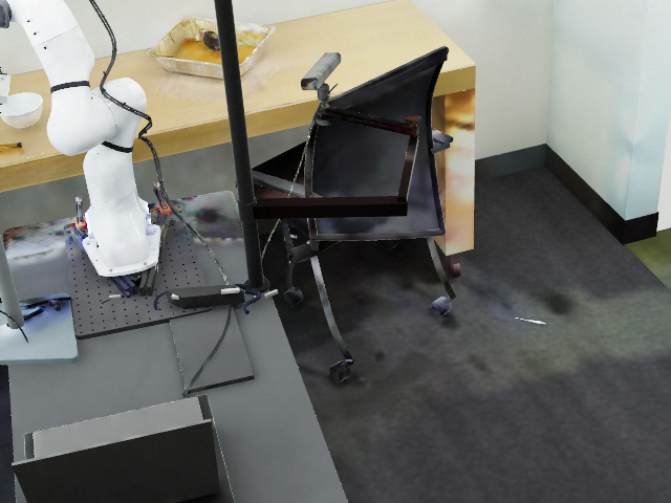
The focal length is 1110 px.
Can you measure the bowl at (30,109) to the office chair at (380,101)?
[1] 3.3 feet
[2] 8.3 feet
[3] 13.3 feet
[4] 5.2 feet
1
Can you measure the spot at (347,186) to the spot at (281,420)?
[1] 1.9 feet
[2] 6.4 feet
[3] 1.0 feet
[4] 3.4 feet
4
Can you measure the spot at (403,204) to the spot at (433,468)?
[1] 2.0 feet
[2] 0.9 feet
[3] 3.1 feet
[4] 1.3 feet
3
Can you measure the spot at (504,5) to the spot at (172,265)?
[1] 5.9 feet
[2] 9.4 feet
1
